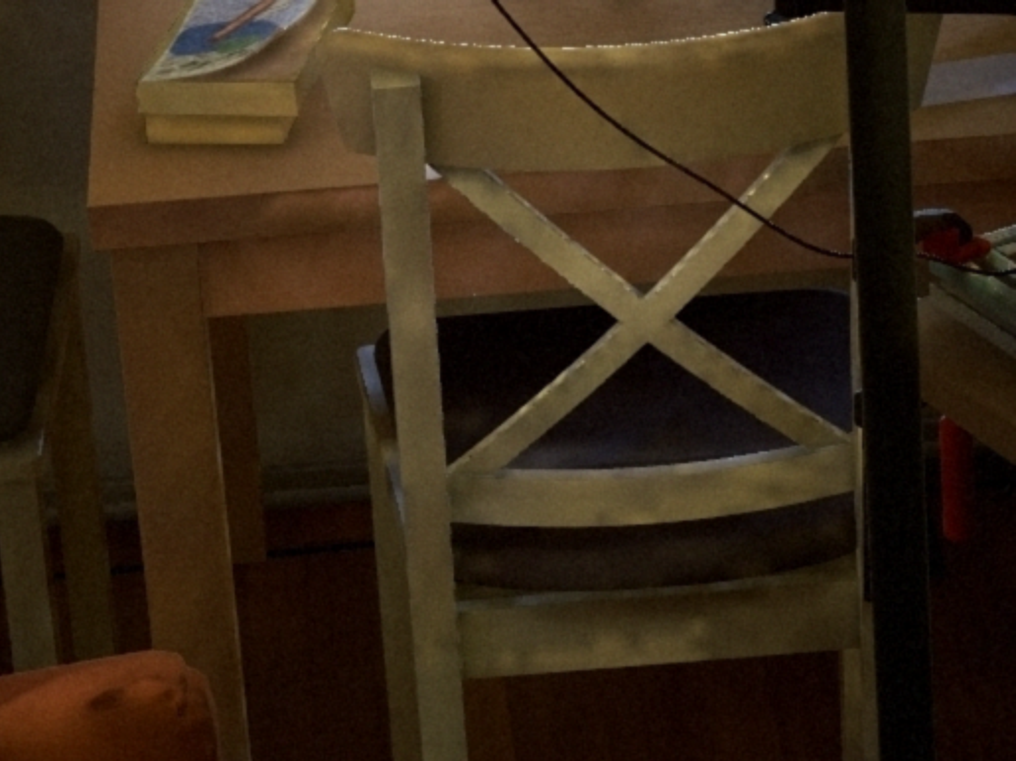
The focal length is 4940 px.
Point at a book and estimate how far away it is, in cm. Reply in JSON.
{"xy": [255, 127], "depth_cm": 360.3}
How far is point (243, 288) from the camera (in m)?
3.589
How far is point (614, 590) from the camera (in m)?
3.576
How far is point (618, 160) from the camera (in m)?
3.347
